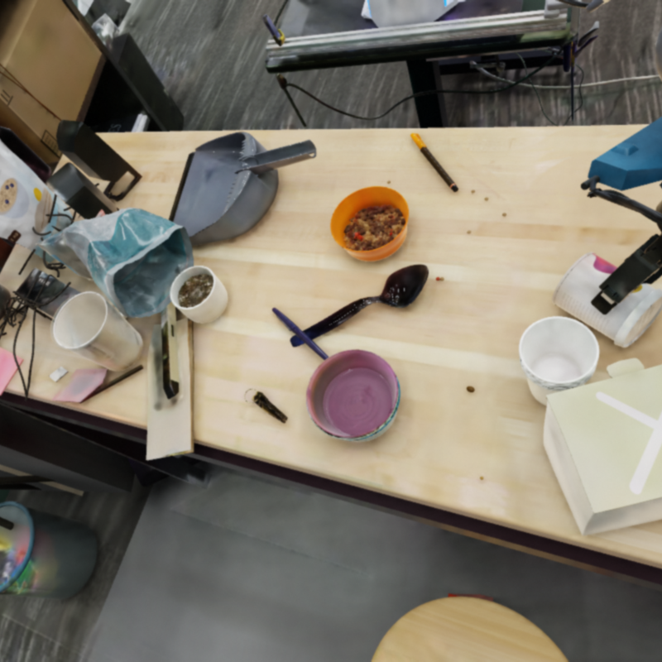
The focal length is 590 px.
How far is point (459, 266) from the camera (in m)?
0.85
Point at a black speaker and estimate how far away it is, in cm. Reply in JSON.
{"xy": [83, 193], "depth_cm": 100.3}
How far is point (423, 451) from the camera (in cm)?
75.0
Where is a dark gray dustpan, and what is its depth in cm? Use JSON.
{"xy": [212, 205], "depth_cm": 106.5}
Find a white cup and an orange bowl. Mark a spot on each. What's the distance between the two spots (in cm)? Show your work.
White cup: pixel (80, 328), depth ≈ 96.2 cm
Orange bowl: pixel (380, 198), depth ≈ 91.5 cm
Gap across the image ≈ 52.3 cm
Depth gap = 96.2 - 91.5 = 4.7 cm
Total distance = √(gap across the image² + depth gap²) = √(52.3² + 4.7²) = 52.5 cm
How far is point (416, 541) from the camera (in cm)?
162.2
